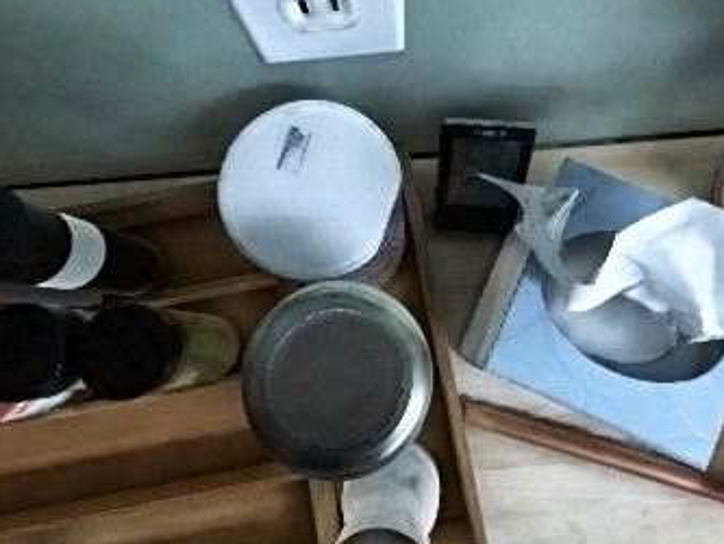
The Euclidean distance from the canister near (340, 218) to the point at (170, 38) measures 0.112m.
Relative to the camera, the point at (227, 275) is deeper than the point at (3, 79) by 0.111m.
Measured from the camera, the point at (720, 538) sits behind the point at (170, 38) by 0.089m.
